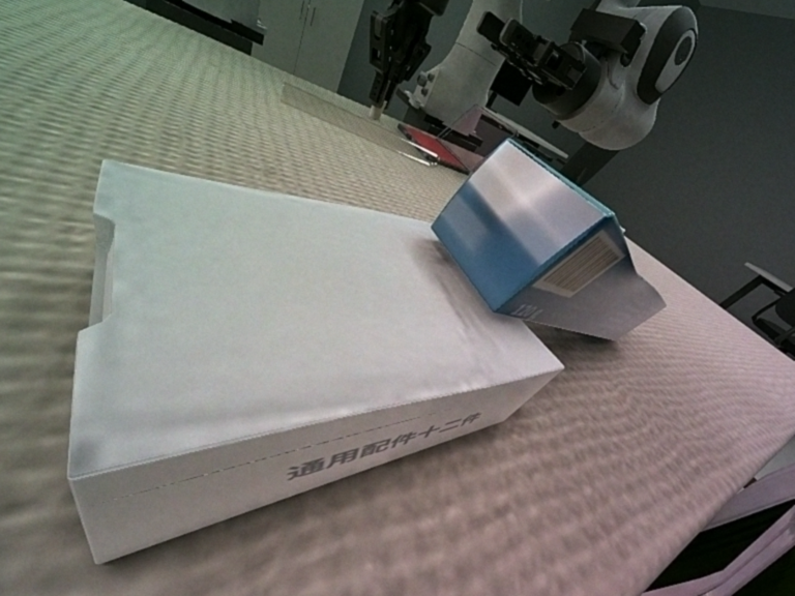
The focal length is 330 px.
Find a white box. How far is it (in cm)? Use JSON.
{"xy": [251, 321], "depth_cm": 7.3}
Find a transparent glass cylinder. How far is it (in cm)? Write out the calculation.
Location: (323, 110)
Edges: (281, 91), (439, 163)
Apparent size = √((439 - 281)² + (163 - 91)²) = 174 px
Real size ≈ 19.0 cm
Distance from the camera = focal length × real size / apparent size = 330 × 19.0 / 174 = 36.0 cm
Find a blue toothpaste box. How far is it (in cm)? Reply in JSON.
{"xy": [519, 271], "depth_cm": 11.4}
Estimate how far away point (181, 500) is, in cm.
6.1
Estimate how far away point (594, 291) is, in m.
0.146
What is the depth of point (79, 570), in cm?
6.4
